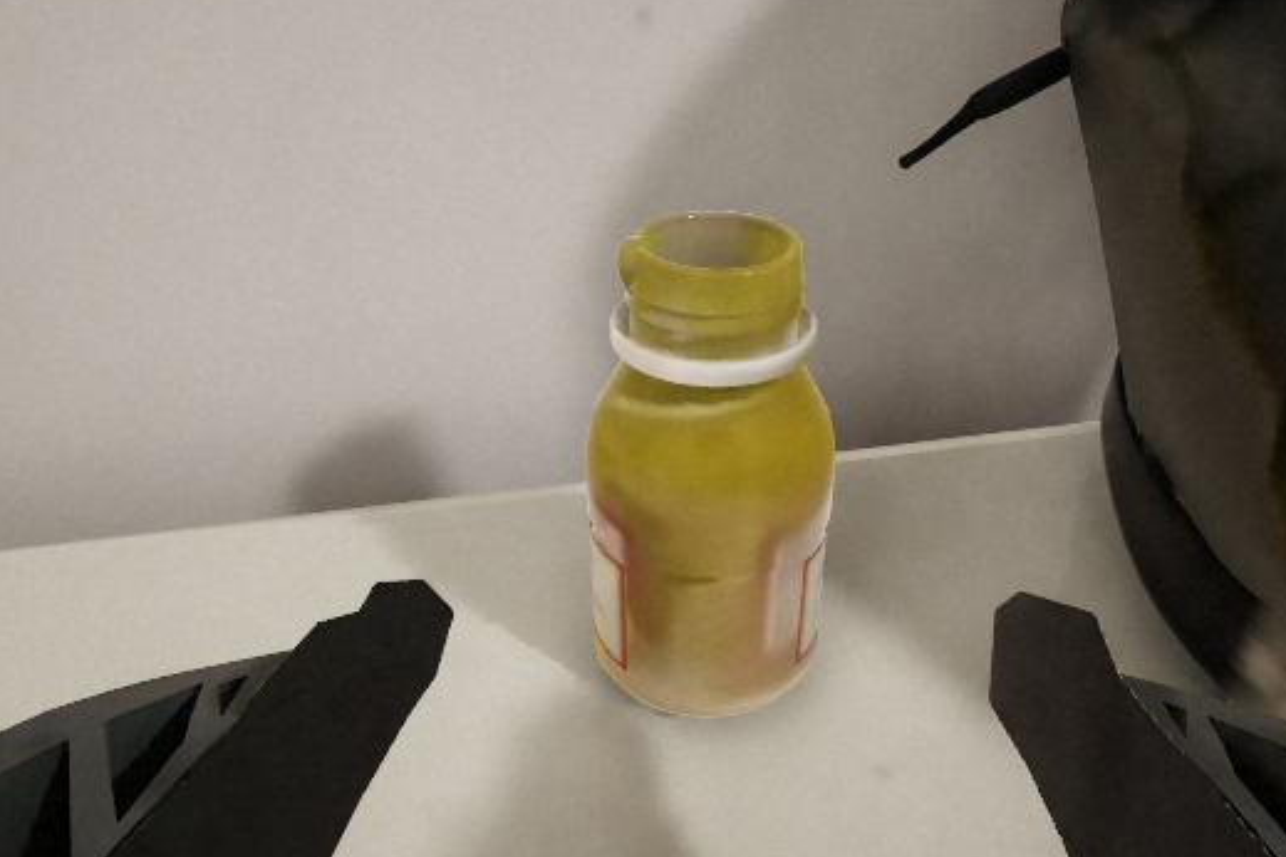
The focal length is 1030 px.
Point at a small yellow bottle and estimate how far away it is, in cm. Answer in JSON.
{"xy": [724, 456], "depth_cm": 15.2}
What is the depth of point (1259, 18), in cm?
15.4
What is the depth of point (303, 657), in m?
0.09
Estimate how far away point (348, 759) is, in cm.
10.2
